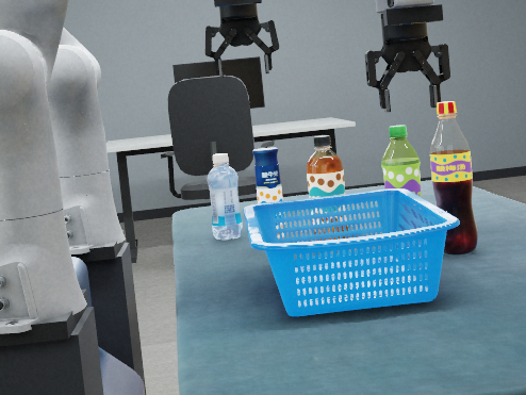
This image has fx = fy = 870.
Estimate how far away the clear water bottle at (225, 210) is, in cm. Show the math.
Actual size ≈ 14.9 cm
Edges: (221, 162), (228, 239)
Size in the image = sqrt((228 - 221)^2 + (239 - 162)^2) = 77 px
Depth = focal length * actual size / size in the image = 870 * 14.9 / 77 = 168.4 cm
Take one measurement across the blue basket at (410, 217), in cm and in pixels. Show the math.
Actual size ≈ 22.5 cm
Edges: (268, 261), (444, 241)
Size in the image = sqrt((444 - 268)^2 + (261 - 241)^2) = 177 px
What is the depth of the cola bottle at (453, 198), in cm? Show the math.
Actual size ≈ 22.2 cm
Edges: (446, 114), (459, 255)
Size in the image = sqrt((459 - 446)^2 + (255 - 114)^2) = 142 px
Depth = focal length * actual size / size in the image = 870 * 22.2 / 142 = 136.0 cm
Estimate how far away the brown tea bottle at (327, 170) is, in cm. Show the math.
Actual size ≈ 6.3 cm
Edges: (306, 173), (342, 169)
Size in the image = sqrt((342 - 306)^2 + (173 - 169)^2) = 36 px
Depth = focal length * actual size / size in the image = 870 * 6.3 / 36 = 152.2 cm
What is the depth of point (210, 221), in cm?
192.1
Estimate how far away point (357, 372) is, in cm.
89.6
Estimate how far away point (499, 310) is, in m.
1.060
